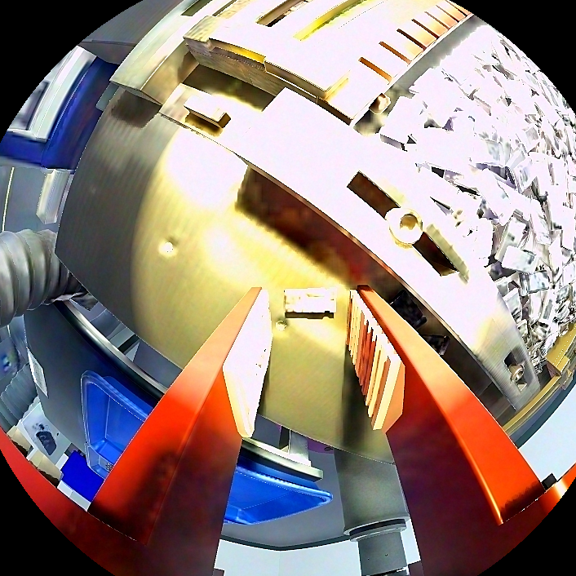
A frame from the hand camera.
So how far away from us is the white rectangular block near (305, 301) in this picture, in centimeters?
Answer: 7.5
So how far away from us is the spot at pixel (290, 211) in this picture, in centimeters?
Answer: 7.0
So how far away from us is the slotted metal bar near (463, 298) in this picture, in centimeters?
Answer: 5.7
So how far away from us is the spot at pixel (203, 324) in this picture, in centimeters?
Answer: 8.4
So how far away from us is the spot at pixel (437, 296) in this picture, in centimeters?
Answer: 5.7
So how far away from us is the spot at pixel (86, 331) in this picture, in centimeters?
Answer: 18.3
